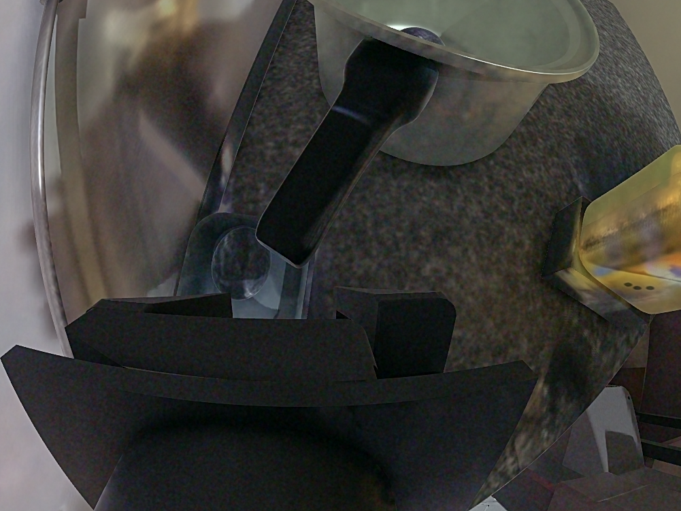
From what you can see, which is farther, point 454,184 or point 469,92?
point 454,184

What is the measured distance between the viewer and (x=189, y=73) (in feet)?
0.638

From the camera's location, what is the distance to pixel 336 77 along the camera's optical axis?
0.768ft

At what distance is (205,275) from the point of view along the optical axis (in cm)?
25.5

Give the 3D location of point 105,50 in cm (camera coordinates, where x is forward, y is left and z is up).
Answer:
(10.8, 11.6, 10.3)

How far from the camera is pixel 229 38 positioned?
23.8cm

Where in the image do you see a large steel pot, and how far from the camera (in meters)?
[528, 41], 0.240 meters

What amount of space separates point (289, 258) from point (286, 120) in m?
0.216

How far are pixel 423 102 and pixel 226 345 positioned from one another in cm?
16.7

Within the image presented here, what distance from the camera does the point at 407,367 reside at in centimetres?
7.9

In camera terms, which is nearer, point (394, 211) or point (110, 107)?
point (110, 107)

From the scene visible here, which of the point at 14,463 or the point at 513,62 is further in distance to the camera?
the point at 513,62

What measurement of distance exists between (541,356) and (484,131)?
0.209 metres

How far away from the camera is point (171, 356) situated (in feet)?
0.184

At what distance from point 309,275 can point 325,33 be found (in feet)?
0.599

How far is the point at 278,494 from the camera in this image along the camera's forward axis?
33 mm

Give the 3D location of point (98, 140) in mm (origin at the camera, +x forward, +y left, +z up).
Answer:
(126, 123, 59)

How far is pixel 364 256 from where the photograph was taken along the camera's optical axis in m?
0.276
